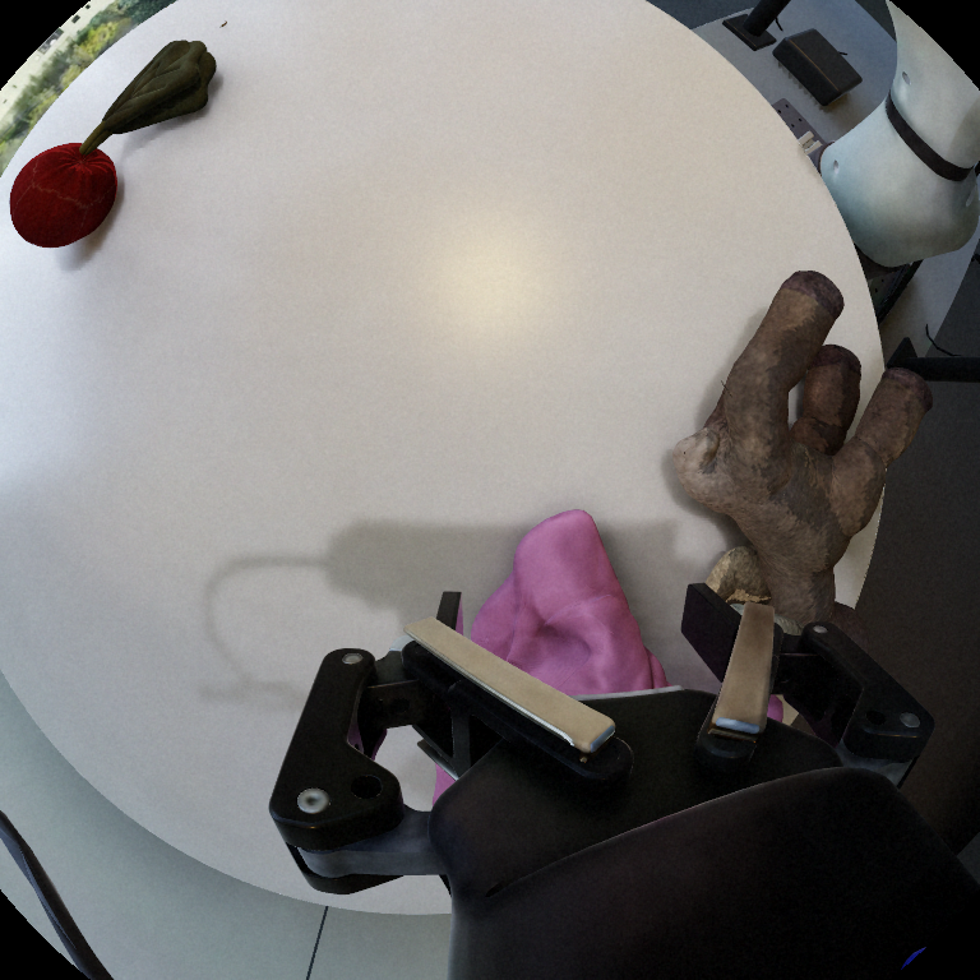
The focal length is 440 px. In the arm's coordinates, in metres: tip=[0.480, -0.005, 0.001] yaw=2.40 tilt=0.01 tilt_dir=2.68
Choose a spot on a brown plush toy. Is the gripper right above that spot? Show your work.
Brown plush toy: pixel (729, 463)
Where the gripper would land: (563, 576)
Error right in the picture ≈ 0.073 m
Error up in the picture ≈ 0.052 m
Picture right, in the arm's axes = (cos(yaw), sin(yaw)) = (cos(2.40), sin(2.40)) = (-0.737, 0.675)
Picture up, in the arm's axes = (-sin(yaw), cos(yaw)) = (-0.675, -0.737)
Move = error right × picture right + error up × picture up = 0.073 × (-0.737, 0.675) + 0.052 × (-0.675, -0.737) = (-0.089, 0.011) m
Goal = tip + move = (0.480, -0.005) + (-0.089, 0.011) = (0.391, 0.006) m
Length of the move = √((-0.089)² + 0.011²) = 0.090 m
Lined up (within 0.02 m)? 0.090 ≥ 0.02, so no
